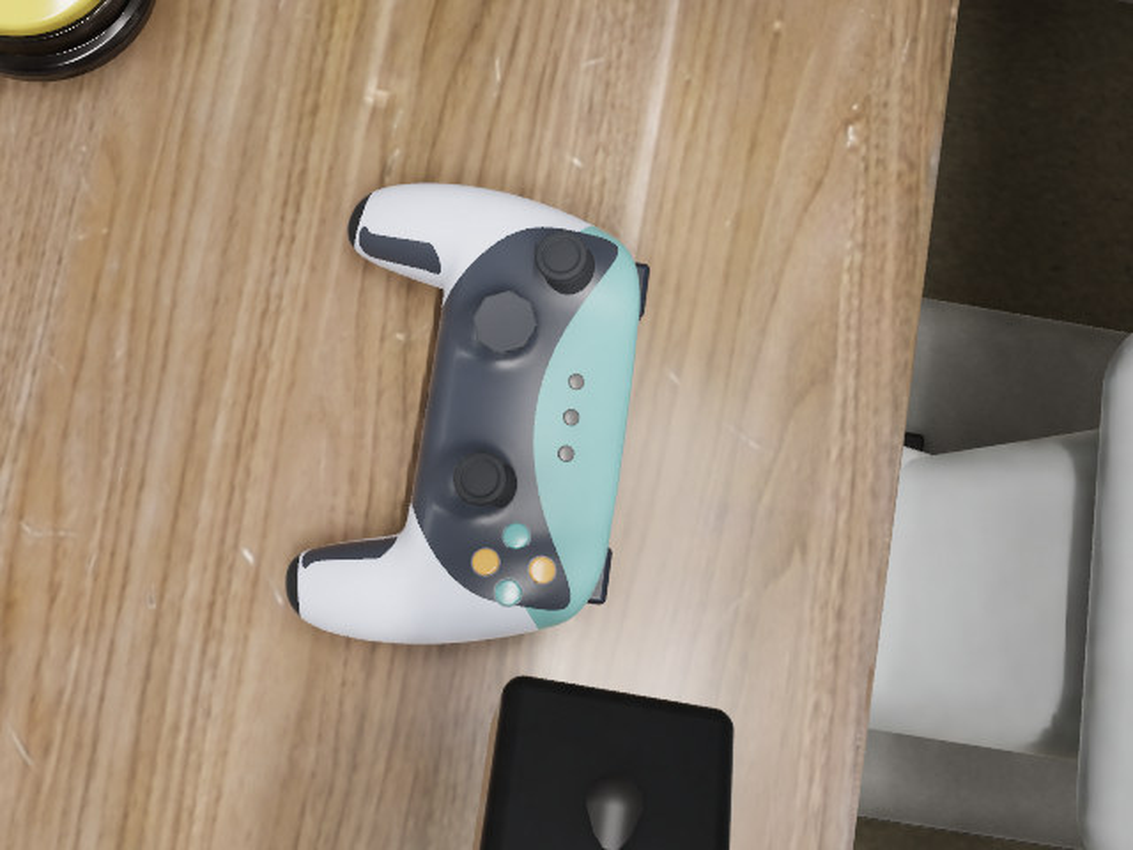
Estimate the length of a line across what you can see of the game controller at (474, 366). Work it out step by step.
Actual span ~ 15.0 cm
Opposite edges: (438, 642), (498, 191)
Span in the image = sqrt((498 - 438)**2 + (642 - 191)**2) = 455 px
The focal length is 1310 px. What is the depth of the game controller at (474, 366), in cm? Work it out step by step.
Distance = focal length * actual span / span in the image = 1310 * 15.0 / 455 = 43.2 cm
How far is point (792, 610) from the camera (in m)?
0.465
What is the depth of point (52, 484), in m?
0.456
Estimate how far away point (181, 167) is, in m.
0.478
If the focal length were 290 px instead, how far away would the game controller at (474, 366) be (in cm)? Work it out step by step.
Distance = focal length * actual span / span in the image = 290 * 15.0 / 455 = 9.6 cm
